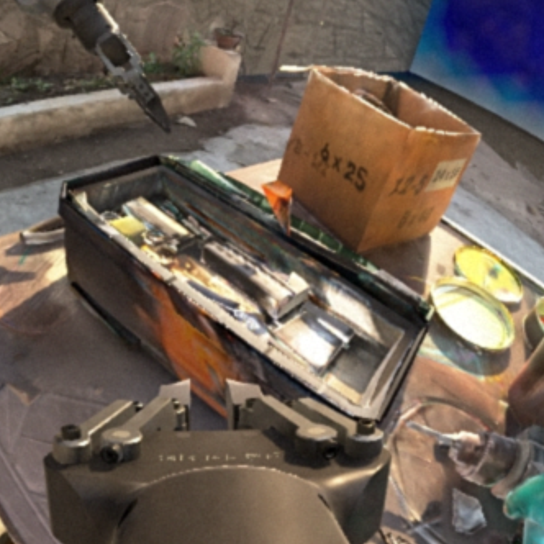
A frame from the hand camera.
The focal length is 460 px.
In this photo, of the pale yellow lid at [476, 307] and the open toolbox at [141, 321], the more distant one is the pale yellow lid.
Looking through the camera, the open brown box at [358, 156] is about 548 mm away.
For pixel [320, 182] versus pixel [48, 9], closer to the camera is pixel [48, 9].
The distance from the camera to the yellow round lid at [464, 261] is 670 mm.
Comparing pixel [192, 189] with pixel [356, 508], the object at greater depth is pixel [192, 189].
